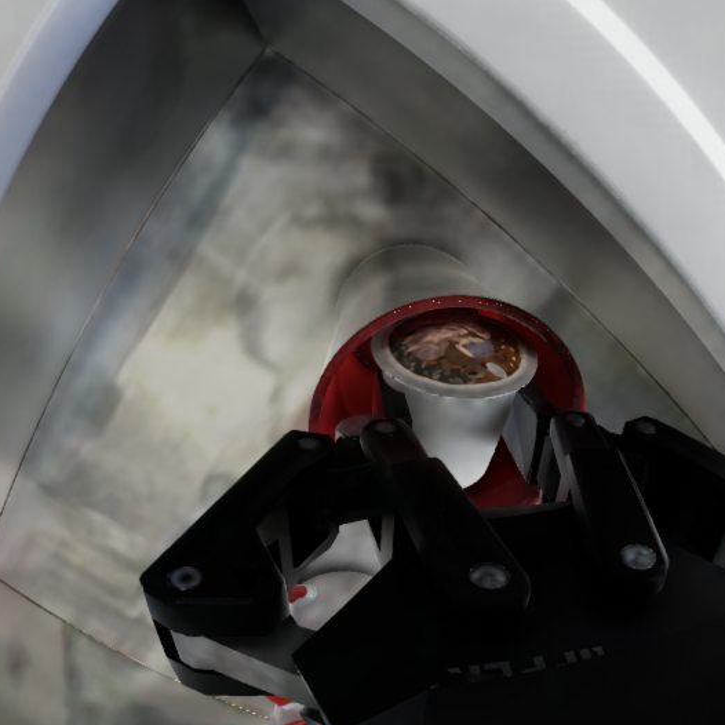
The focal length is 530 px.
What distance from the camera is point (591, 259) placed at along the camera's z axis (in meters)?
0.148

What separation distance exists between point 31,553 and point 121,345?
194mm

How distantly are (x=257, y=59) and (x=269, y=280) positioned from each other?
0.107m

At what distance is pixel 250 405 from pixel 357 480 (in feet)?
0.559

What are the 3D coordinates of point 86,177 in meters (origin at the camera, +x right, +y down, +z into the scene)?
(-0.080, -0.054, 0.133)

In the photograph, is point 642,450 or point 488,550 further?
point 642,450

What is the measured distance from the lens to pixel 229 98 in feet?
0.715

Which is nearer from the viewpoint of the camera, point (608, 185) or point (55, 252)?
point (608, 185)

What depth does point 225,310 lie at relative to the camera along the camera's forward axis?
259mm

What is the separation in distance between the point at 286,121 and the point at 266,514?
0.191 metres

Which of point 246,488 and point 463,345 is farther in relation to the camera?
point 463,345

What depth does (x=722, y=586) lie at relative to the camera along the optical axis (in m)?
0.074

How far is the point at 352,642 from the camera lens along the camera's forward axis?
0.071 metres

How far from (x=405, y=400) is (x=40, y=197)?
4.40 inches

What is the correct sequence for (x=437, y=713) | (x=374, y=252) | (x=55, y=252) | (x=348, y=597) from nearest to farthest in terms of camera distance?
(x=437, y=713), (x=55, y=252), (x=374, y=252), (x=348, y=597)

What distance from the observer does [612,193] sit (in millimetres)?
80

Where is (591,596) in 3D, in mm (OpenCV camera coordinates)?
(37, 38, 75)

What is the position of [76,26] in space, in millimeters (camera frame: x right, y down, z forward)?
(-52, -62, 74)

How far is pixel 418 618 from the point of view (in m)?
0.075

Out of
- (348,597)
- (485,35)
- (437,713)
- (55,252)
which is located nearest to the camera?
(437,713)

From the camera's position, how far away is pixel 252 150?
22.9cm

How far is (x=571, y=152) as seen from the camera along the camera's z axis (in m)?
0.078

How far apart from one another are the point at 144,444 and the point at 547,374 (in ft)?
0.736
